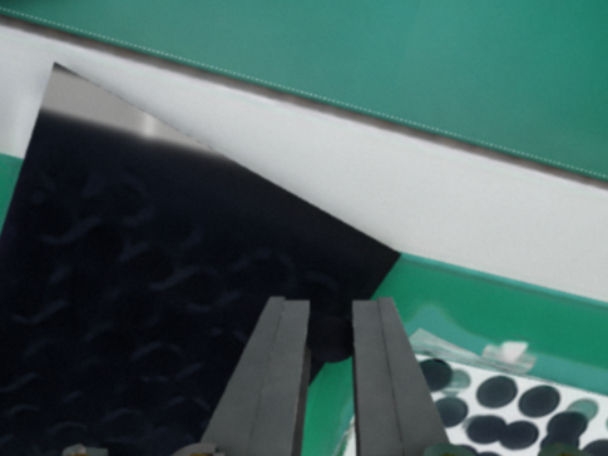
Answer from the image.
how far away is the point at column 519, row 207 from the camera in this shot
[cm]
14.3 cm
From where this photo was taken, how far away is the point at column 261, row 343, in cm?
10.5 cm
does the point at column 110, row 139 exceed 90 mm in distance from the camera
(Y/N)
Y
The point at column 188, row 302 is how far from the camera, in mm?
163 mm
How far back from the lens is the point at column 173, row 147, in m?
0.142 m
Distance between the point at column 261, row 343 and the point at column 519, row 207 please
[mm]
103 mm
